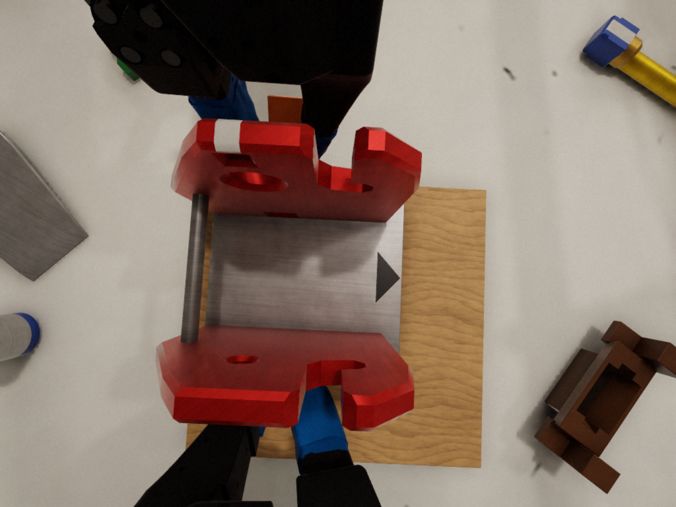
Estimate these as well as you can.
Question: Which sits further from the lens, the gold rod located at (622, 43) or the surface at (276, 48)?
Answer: The gold rod located at (622, 43)

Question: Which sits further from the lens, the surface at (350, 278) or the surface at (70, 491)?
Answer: The surface at (70, 491)

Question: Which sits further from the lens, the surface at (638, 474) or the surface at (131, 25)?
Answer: The surface at (638, 474)

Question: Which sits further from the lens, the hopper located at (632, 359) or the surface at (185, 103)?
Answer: The surface at (185, 103)

